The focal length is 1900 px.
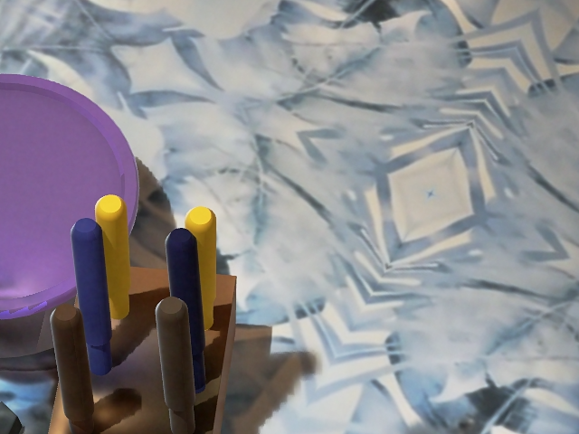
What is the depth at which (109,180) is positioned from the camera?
1.014m

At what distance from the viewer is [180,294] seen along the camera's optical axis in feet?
2.961

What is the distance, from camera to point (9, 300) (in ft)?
3.181

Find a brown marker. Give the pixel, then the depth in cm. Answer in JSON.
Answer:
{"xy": [65, 338], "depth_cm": 87.1}

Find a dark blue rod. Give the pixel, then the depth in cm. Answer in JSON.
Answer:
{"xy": [94, 278], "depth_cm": 90.5}

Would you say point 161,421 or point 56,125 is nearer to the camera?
point 161,421

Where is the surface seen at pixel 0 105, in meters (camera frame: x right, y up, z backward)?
(-0.158, 0.061, -1.036)

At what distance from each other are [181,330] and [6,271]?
0.151m

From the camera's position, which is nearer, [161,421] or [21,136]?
[161,421]

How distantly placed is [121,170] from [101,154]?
0.016 metres

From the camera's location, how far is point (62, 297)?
97.3 cm

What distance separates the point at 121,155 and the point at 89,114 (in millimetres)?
33

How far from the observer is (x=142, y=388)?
3.122 ft

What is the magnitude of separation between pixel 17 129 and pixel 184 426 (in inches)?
7.99

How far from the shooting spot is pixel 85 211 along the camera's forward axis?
100.3cm

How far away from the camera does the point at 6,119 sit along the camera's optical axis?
1031mm

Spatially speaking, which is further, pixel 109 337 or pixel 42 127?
pixel 42 127

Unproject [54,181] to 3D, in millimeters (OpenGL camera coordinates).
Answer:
(-125, 19, -1012)

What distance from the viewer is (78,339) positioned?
87.5 centimetres
